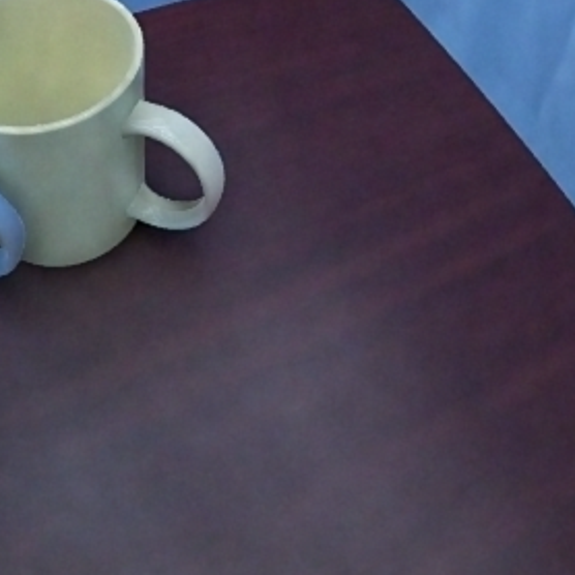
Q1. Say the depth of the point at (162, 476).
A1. 0.261 metres

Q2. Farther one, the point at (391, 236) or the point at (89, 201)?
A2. the point at (391, 236)

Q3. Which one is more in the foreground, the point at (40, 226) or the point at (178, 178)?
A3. the point at (40, 226)

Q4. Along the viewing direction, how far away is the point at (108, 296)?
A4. 0.291 metres

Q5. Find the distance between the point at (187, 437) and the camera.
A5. 0.270 metres

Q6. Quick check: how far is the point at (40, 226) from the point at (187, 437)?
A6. 0.105 metres

